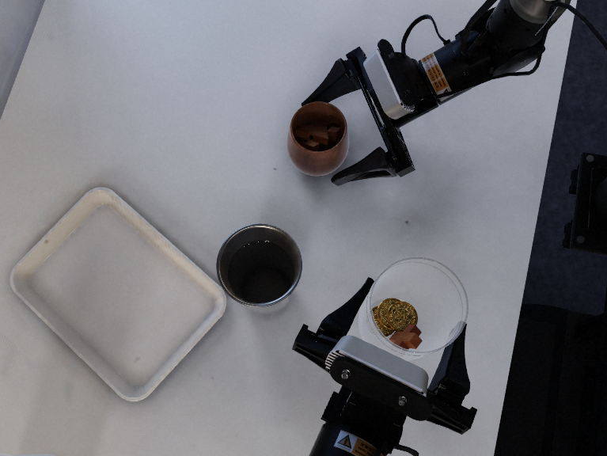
Can you tell me which is farther away, the point at column 525, row 147 or the silver metal cup located at column 267, row 283?

the point at column 525, row 147

Please tell me the depth of the brown wooden cup located at column 312, row 109 as seen from the camera. (Unit: centimeters)

79.5 cm

please estimate depth for the point at column 579, row 177
(Unit: centimeters)

81.9 cm

In terms of depth, which comes first from the camera: the point at column 358, row 382 or the point at column 150, row 431?

the point at column 358, row 382

